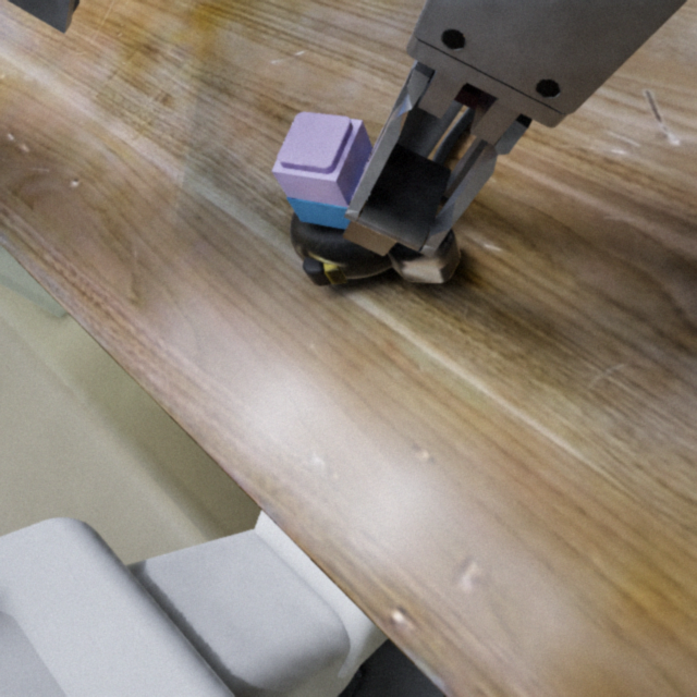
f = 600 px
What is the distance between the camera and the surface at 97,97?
about 446 mm
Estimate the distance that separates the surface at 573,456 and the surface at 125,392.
about 1329 mm
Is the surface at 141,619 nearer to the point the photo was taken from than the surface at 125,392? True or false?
true
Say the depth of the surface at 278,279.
about 336 mm
